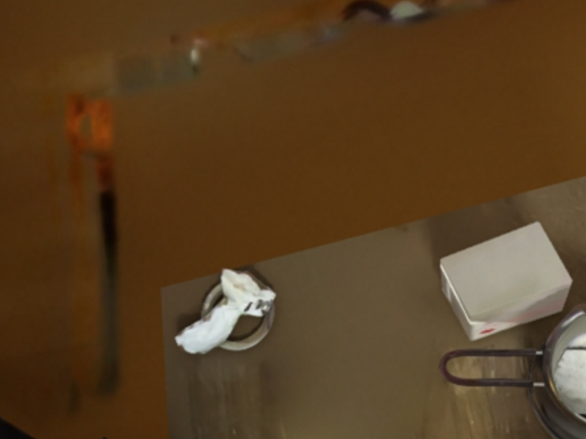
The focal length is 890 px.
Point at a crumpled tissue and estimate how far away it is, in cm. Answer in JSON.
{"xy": [248, 299], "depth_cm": 115.7}
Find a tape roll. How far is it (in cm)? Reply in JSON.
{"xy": [231, 346], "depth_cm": 115.7}
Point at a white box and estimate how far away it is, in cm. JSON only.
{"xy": [485, 306], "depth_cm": 104.4}
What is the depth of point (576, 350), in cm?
104.4
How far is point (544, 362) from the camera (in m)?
0.99
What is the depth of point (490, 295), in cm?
105.0
